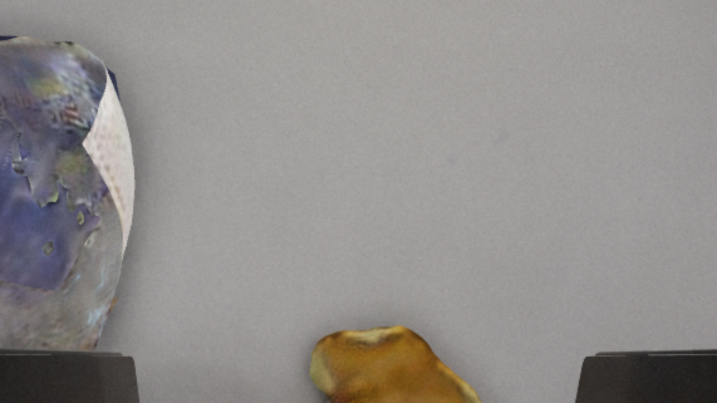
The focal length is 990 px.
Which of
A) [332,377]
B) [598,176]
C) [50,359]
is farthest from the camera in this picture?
[598,176]

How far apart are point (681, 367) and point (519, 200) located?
0.418 feet

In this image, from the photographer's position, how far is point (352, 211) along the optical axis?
207mm

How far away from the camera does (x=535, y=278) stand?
0.206 metres

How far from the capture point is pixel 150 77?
214mm

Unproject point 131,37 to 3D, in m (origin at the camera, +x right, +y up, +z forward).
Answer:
(-0.051, 0.037, 0.217)

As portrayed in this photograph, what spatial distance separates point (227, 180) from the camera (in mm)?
207

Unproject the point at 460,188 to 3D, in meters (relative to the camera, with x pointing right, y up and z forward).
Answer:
(0.022, 0.003, 0.211)

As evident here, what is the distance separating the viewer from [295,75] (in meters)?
0.217

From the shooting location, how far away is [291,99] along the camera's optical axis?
215mm

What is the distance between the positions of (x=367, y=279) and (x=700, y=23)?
10.0cm

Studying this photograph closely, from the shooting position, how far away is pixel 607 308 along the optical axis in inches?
8.08

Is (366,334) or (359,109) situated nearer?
(366,334)

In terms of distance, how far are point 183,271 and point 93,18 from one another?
6.3 centimetres

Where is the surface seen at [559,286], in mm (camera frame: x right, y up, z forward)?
(41, -18, 206)

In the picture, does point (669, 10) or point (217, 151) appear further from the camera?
point (669, 10)

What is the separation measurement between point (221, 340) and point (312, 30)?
73 millimetres

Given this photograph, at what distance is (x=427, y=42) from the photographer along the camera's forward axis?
22.3cm

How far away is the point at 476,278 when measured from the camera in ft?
0.672

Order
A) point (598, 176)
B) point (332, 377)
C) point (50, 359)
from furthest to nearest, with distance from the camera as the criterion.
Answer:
point (598, 176)
point (332, 377)
point (50, 359)

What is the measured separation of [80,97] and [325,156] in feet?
0.172

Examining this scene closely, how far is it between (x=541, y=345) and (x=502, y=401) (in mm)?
14
